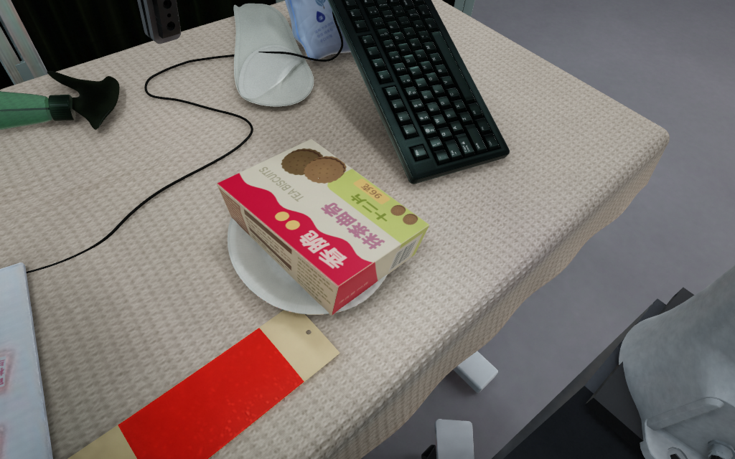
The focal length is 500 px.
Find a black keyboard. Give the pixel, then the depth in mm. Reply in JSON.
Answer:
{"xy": [444, 94], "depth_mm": 627}

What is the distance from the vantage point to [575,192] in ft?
1.958

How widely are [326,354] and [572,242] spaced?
0.343m

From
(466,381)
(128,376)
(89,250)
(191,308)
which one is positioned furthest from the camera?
(466,381)

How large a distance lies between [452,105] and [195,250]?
0.353 meters

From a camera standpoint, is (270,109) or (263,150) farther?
(270,109)

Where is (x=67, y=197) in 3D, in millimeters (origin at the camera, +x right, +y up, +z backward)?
(-327, 35, -542)

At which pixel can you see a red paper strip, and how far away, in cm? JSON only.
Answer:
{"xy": [242, 398], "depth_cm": 41.8}

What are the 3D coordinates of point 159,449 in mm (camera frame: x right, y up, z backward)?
(-163, -172, -389)

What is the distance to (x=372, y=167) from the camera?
0.601 meters

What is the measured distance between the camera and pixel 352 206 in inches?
18.63

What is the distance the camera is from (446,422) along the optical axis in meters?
0.931

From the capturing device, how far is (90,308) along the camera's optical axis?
18.23 inches

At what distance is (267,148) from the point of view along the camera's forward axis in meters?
0.610

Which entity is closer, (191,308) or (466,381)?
(191,308)

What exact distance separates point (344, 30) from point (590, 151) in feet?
1.160

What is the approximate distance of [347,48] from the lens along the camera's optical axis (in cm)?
70.9

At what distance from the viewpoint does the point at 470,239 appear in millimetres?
542

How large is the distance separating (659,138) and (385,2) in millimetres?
412
